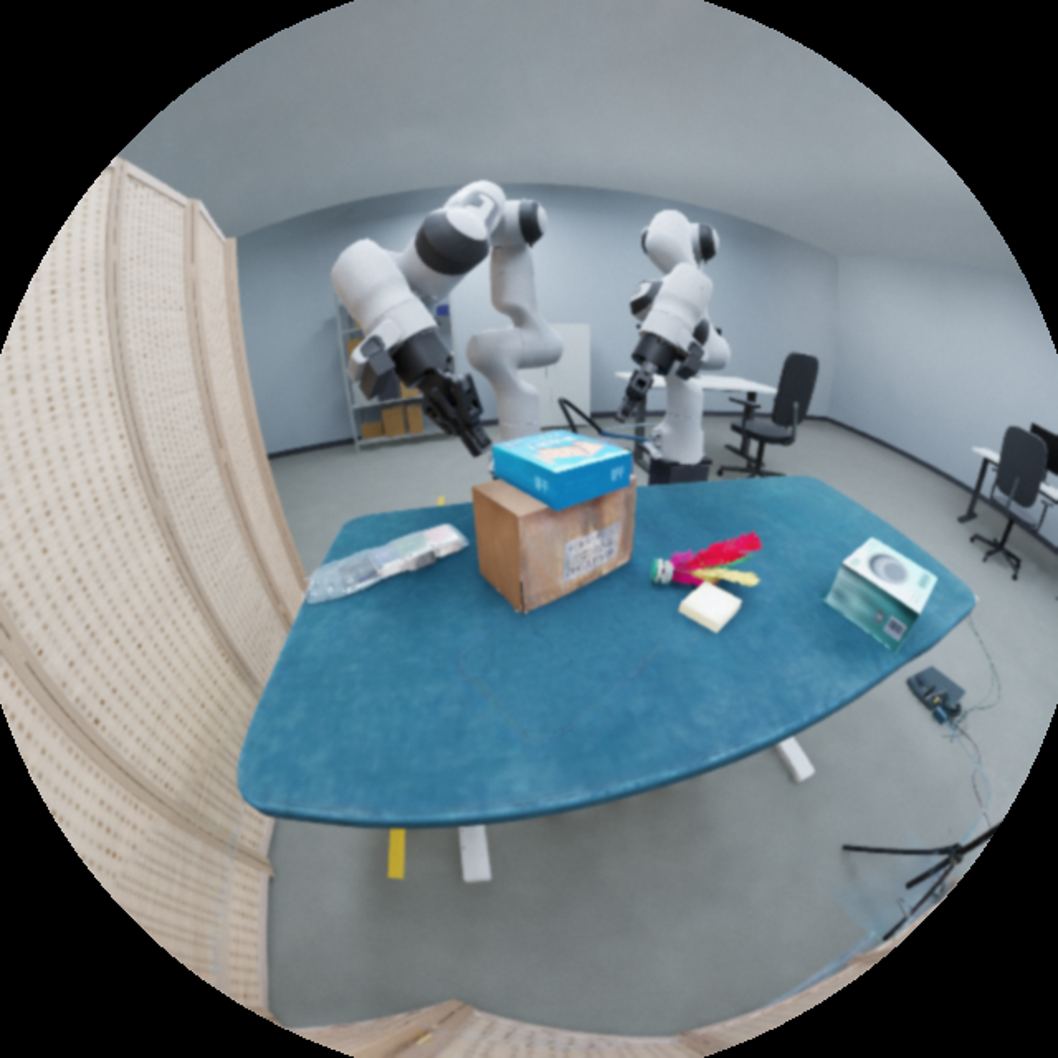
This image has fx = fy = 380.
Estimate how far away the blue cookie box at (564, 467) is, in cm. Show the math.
Real size: about 18.9 cm
Endpoints: (505, 481), (631, 453)
Size in pixels = sqrt((631 - 505)^2 + (481 - 453)^2) = 129 px
Distance = focal length * real size / size in pixels = 380 * 18.9 / 129 = 55.7 cm
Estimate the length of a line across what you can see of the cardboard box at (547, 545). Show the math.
Real size: about 26.1 cm
Endpoints: (477, 548), (633, 542)
Size in pixels = sqrt((633 - 477)^2 + (548 - 542)^2) = 156 px
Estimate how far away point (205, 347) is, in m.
0.762
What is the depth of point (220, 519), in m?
0.885
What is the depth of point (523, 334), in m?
0.853
